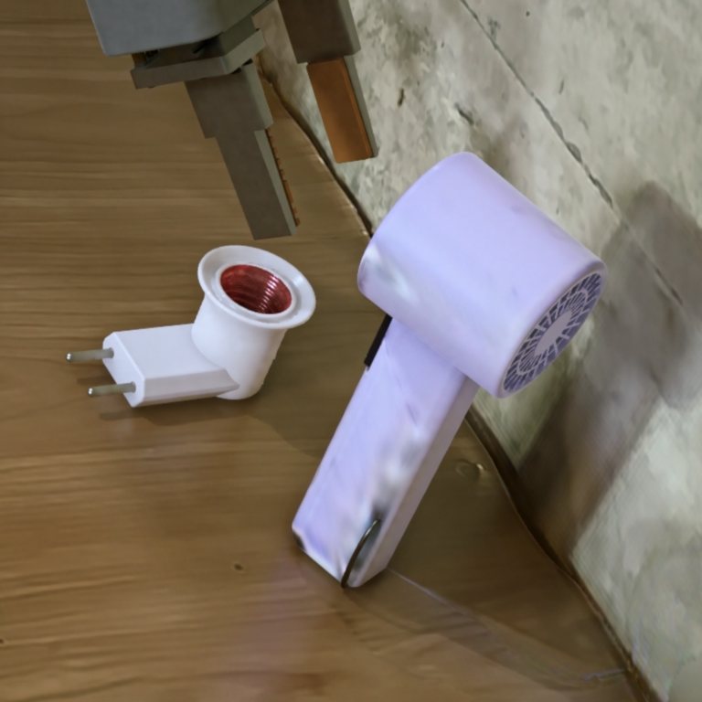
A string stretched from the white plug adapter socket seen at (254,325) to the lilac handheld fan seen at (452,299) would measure 13.1 centimeters.
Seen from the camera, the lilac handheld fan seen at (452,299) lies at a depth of 70.7 centimeters.
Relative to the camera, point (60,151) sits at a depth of 93.3 centimeters.
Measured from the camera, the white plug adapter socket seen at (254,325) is 82.0 centimeters away.
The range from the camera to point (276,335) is 83.4 centimeters.
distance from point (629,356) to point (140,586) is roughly 19.4 centimeters
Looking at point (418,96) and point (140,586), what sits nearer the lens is point (140,586).
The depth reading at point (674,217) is 79.4 centimeters.
